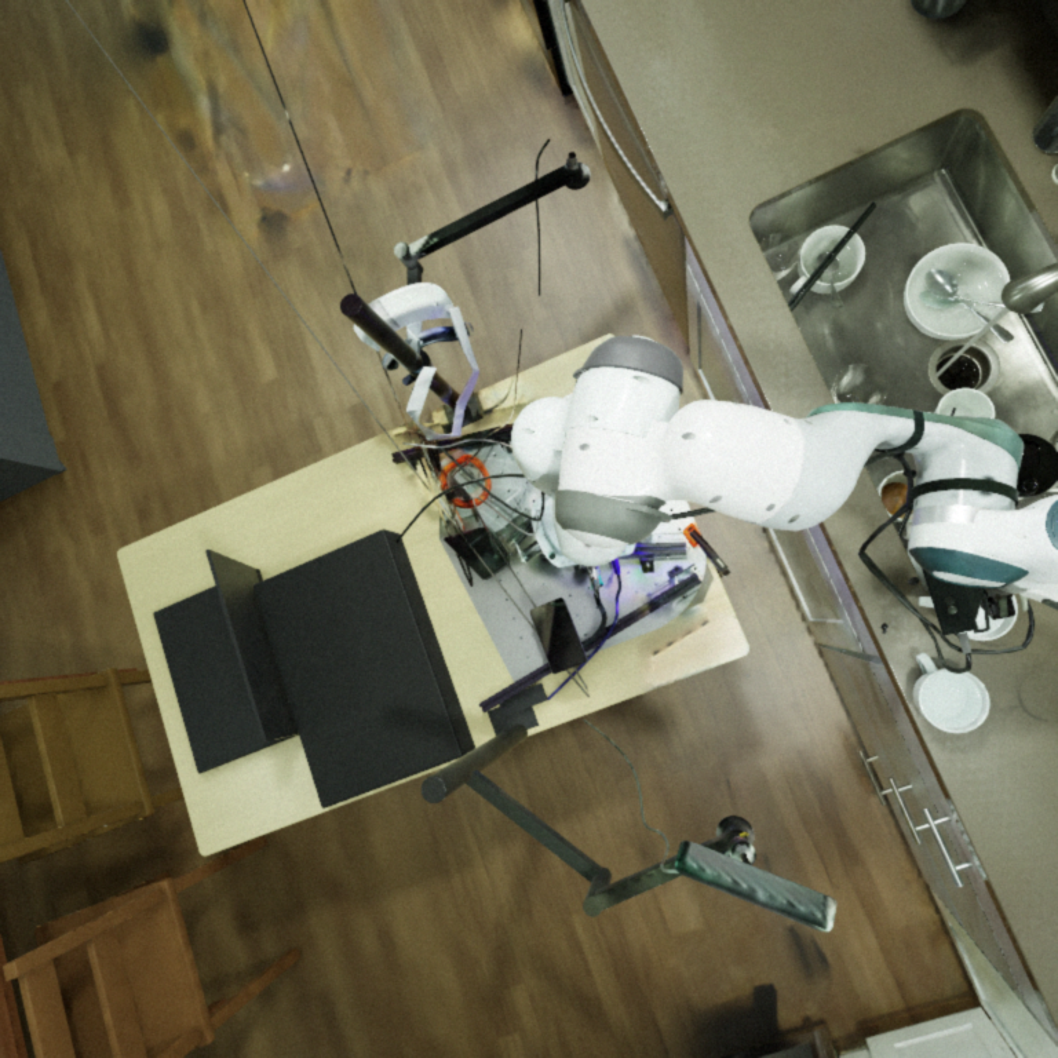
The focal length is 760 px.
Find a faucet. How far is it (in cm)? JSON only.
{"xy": [1022, 291], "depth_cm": 102.2}
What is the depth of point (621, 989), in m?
2.061
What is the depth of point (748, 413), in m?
0.698
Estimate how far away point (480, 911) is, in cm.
217.0
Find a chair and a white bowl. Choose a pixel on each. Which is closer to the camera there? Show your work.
Chair: at (109, 973), depth ~ 167.8 cm
White bowl: at (965, 277), depth ~ 132.6 cm
Depths: 132.6 < 167.8
Answer: white bowl
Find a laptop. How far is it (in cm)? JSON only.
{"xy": [256, 714], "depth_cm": 131.5}
